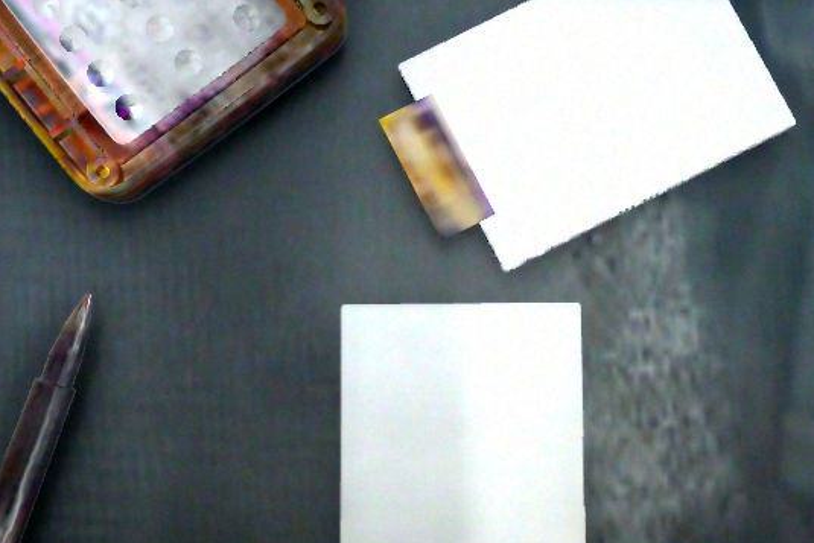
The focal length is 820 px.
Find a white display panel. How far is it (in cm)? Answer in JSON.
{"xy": [496, 476], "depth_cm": 13.9}
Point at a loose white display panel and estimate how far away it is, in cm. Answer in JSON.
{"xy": [553, 95], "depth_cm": 14.5}
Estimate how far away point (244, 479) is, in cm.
14.2
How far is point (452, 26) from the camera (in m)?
0.148
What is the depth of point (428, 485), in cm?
13.9
